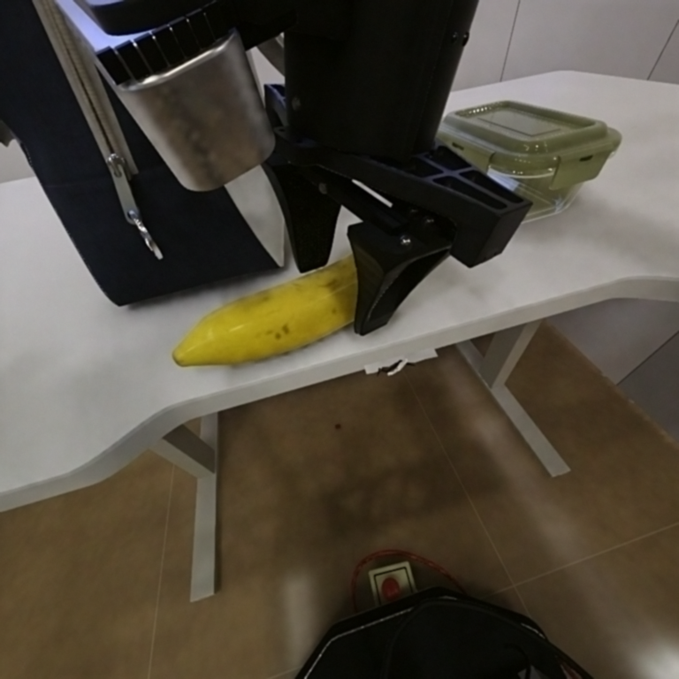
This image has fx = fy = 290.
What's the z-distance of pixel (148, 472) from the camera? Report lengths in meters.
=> I'd say 0.921 m.
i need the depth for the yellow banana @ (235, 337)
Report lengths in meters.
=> 0.147 m or so.
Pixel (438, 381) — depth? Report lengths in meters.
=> 1.021 m, roughly.
